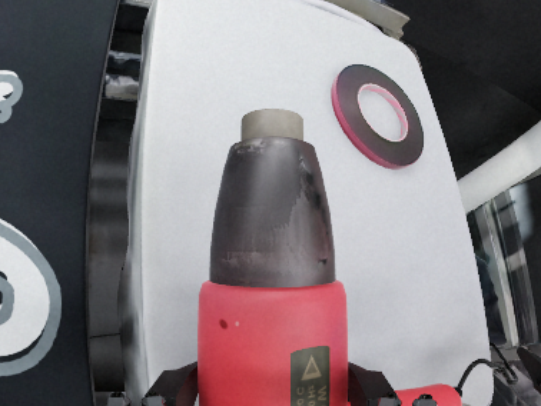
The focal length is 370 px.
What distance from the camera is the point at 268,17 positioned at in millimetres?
398

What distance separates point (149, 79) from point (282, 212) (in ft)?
0.717

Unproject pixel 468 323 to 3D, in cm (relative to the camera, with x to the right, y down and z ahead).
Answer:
(24.1, 15.1, 38.9)

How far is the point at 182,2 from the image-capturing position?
0.346 metres

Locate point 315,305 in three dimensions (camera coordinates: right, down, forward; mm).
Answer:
(18, 41, 143)

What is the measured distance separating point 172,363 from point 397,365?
0.215 meters

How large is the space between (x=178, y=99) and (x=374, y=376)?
0.869ft

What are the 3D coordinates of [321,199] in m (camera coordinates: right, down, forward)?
(0.023, -0.002, 0.164)

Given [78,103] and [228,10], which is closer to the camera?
[78,103]

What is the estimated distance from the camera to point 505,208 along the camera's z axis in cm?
86.0

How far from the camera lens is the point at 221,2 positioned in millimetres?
372

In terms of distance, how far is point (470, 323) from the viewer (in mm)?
390

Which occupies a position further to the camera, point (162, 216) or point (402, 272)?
point (402, 272)

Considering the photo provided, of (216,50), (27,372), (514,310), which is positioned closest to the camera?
(27,372)

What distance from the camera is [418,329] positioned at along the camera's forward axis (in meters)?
0.348

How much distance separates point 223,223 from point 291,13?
0.364m

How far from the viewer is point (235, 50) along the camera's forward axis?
0.356 m

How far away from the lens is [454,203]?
44.7cm

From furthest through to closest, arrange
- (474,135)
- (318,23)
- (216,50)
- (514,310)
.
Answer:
(474,135) > (514,310) > (318,23) > (216,50)

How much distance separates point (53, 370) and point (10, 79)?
0.227 metres

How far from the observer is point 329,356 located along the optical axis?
144mm

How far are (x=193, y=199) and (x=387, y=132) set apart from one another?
10.23 inches

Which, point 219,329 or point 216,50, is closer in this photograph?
point 219,329
